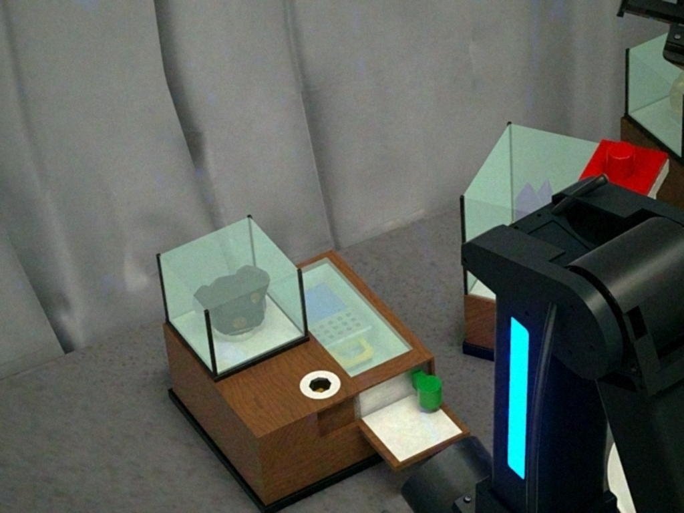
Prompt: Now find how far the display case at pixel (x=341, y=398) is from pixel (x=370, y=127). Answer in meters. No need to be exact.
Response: 0.3 m

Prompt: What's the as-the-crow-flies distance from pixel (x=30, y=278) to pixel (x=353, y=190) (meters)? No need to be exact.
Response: 0.3 m

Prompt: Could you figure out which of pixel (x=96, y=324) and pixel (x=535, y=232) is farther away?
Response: pixel (x=96, y=324)

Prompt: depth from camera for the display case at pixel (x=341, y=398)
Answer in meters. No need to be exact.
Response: 1.8 m

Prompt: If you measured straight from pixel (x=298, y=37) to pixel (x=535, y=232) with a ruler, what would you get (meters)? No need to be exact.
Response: 0.7 m

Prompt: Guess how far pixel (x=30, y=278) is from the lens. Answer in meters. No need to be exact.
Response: 2.0 m

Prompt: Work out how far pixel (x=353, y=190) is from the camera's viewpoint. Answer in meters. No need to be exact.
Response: 2.0 m

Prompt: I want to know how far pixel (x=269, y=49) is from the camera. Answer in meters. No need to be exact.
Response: 1.9 m

